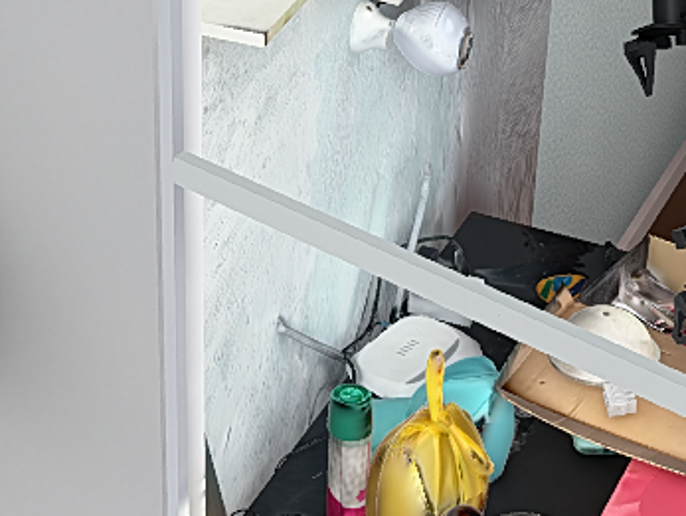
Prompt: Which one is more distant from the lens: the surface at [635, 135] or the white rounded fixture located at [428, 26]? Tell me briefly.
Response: It's the surface at [635, 135].

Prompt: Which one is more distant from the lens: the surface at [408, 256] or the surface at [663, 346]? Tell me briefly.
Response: It's the surface at [663, 346].

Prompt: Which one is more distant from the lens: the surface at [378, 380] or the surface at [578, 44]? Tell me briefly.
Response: It's the surface at [578, 44].

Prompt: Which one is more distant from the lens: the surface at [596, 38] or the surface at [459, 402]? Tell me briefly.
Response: It's the surface at [596, 38].

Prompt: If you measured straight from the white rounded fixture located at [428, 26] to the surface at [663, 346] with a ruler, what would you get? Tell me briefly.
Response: 0.51 meters

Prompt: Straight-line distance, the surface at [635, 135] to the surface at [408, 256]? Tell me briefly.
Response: That's roughly 2.94 meters.

